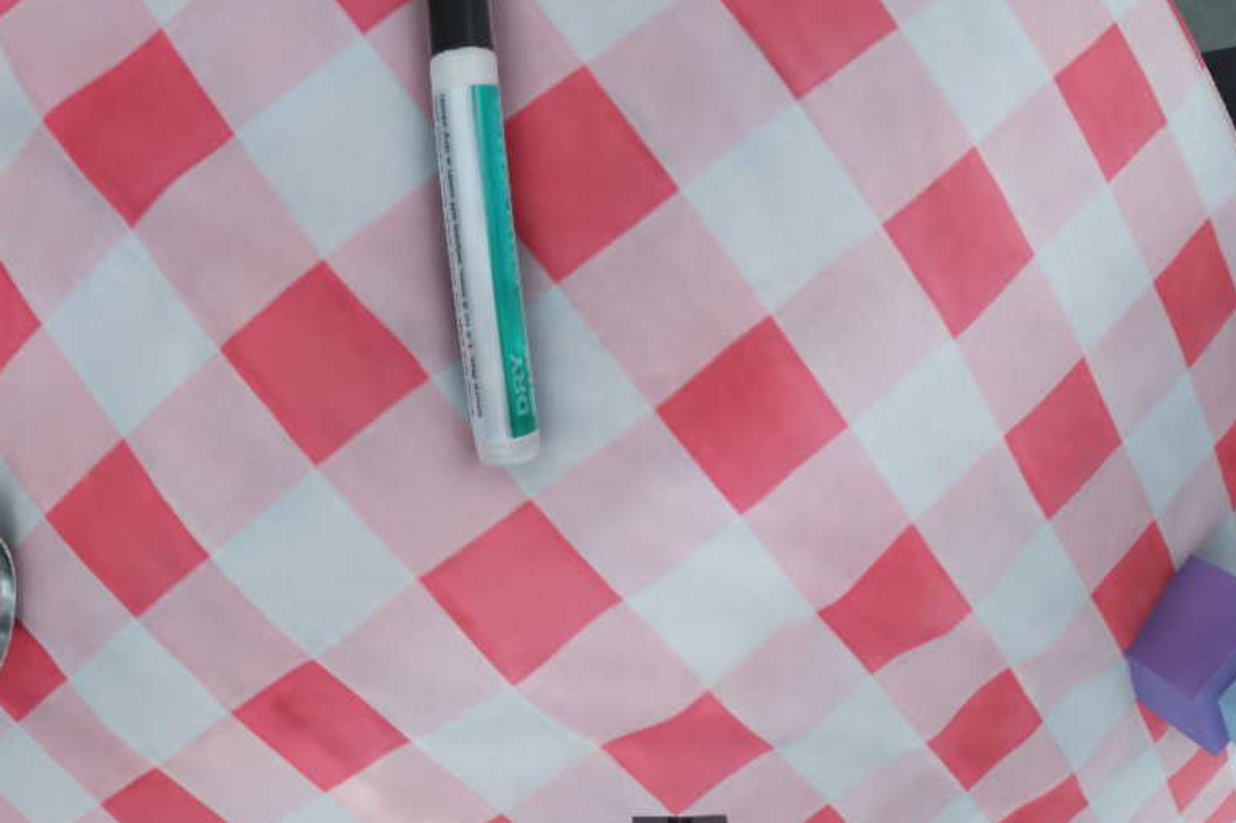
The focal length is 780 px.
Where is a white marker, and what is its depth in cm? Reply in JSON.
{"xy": [487, 217], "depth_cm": 17.5}
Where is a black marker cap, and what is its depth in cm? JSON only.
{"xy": [472, 21], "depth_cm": 16.9}
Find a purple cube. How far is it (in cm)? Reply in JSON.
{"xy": [1215, 648], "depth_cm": 21.0}
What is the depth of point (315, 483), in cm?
19.3
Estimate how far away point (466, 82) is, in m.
0.170
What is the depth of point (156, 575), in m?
0.186
